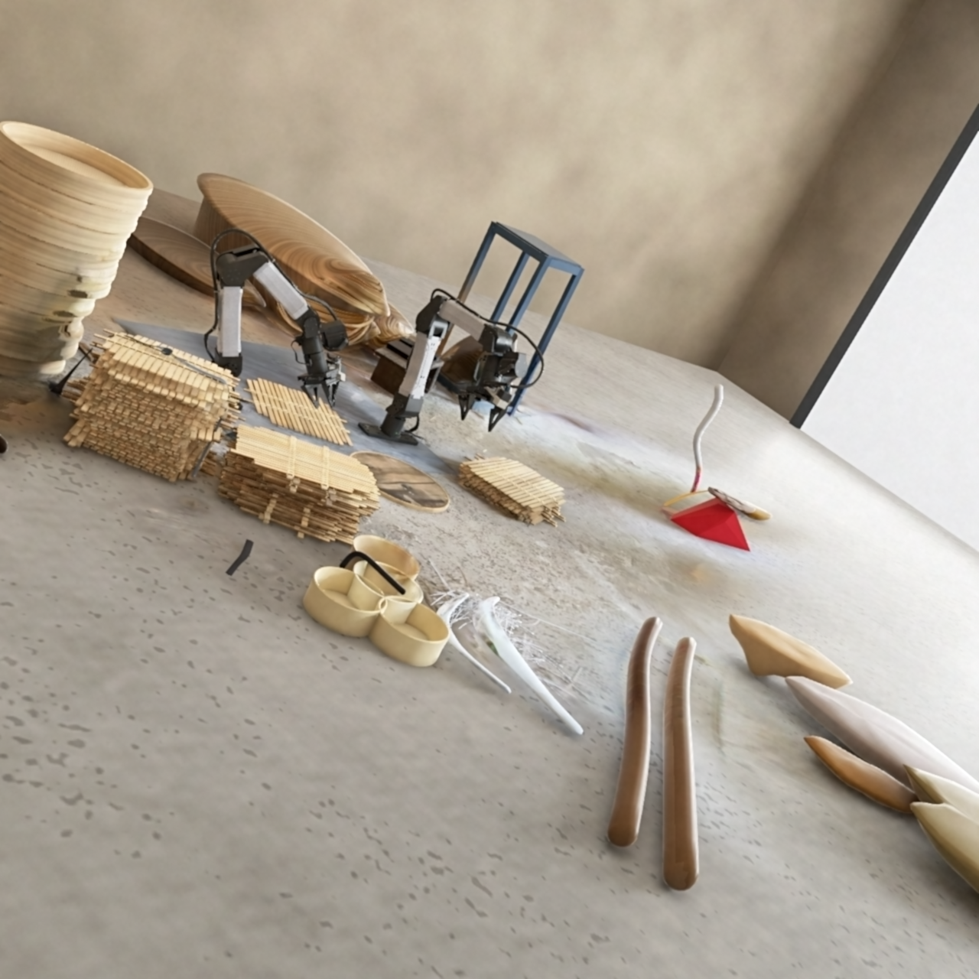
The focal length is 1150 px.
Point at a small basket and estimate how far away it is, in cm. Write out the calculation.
Pixel: (423, 641)
Endpoints: (377, 615), (441, 648)
Size in pixels = sqrt((441 - 377)**2 + (648 - 615)**2) = 72 px
True size ~ 14.9 cm
Depth = focal length * true size / size in pixels = 1150 * 14.9 / 72 = 238.0 cm
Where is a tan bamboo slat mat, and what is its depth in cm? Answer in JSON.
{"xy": [315, 423], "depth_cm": 331.8}
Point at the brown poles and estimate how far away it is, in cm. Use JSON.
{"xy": [674, 744], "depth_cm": 243.8}
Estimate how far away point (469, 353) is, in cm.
430.4
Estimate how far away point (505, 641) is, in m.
2.510
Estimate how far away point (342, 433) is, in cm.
334.1
